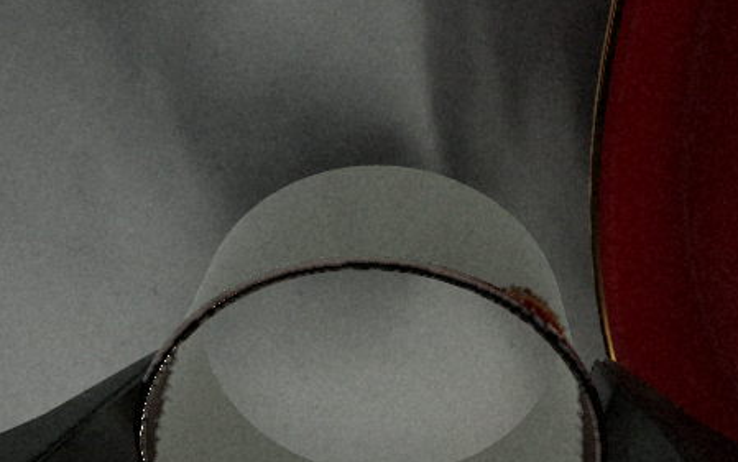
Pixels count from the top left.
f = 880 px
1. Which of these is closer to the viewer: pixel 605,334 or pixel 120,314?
pixel 605,334
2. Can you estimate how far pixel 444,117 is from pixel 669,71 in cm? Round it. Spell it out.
four centimetres
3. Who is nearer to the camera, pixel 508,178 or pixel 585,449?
pixel 585,449
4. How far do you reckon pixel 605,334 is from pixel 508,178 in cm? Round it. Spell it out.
four centimetres
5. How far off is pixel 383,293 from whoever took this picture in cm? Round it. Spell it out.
eighteen centimetres
